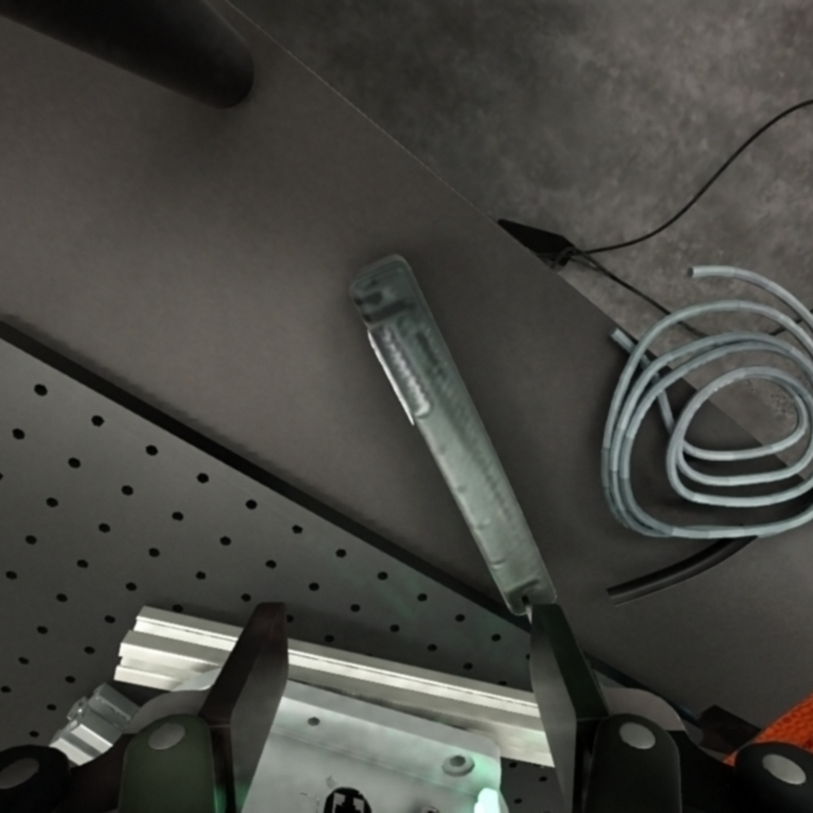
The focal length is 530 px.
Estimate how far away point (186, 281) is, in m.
0.23
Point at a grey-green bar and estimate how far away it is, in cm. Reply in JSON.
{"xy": [389, 301], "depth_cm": 19.4}
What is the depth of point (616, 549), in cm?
29.0
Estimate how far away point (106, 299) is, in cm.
22.6
